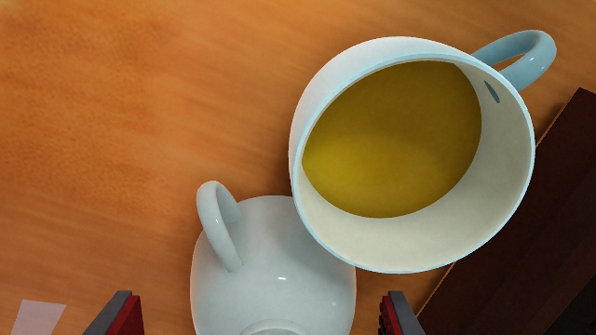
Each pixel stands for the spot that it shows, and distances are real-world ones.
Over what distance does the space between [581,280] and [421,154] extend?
57 millimetres

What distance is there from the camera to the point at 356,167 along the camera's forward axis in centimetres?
14.0

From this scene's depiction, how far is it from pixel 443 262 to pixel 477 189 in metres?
0.026

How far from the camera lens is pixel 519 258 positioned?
0.148m

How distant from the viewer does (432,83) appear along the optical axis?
5.12 inches

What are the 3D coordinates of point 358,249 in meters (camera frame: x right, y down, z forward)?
(0.018, 0.024, 0.130)

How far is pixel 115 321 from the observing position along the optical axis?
5.31 inches

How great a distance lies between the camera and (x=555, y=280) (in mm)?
129

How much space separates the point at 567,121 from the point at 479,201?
4.8 centimetres

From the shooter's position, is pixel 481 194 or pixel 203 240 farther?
pixel 203 240

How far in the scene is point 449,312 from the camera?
17.2 centimetres

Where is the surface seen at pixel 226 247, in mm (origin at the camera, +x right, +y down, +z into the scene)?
(-22, 25, 140)

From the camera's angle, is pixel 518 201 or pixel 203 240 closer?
pixel 518 201

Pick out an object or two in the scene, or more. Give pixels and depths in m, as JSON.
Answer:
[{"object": "cup", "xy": [380, 183], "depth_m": 0.143}]

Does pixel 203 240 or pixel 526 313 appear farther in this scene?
pixel 203 240

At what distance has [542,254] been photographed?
5.35 inches

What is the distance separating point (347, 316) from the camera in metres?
0.151
